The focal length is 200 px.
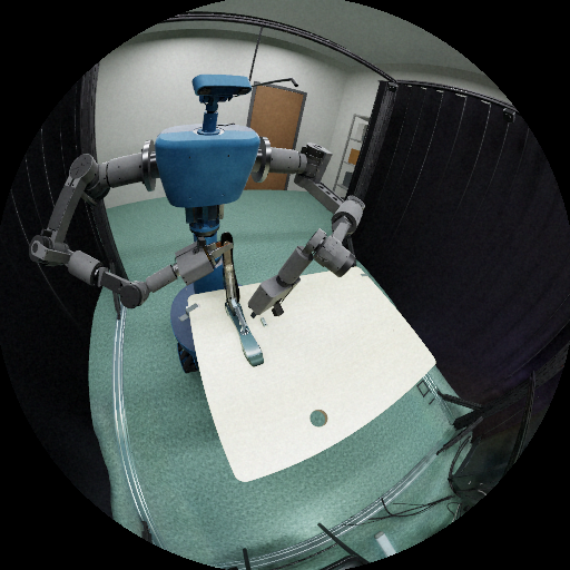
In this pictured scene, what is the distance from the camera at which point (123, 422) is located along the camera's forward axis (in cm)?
67.4

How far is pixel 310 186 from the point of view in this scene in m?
0.689

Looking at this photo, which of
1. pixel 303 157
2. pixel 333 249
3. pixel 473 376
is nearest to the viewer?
pixel 333 249

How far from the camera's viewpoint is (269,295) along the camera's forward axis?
454 mm

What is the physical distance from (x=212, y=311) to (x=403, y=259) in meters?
1.744

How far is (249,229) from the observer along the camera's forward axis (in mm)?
2362

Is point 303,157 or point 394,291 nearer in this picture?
point 303,157

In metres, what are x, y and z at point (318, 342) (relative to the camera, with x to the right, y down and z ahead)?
(0.108, 0.182, 0.613)

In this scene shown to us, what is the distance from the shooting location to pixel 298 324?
0.652 meters

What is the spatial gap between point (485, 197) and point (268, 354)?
163.6cm

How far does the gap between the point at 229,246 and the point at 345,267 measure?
1.046ft

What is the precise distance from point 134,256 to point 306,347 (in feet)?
6.654

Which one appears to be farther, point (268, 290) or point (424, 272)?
point (424, 272)

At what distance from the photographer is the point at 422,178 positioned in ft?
4.141

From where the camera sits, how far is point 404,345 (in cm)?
64.9

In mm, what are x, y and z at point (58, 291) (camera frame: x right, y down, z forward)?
(-1411, 38, 665)

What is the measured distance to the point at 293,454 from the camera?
0.356 meters
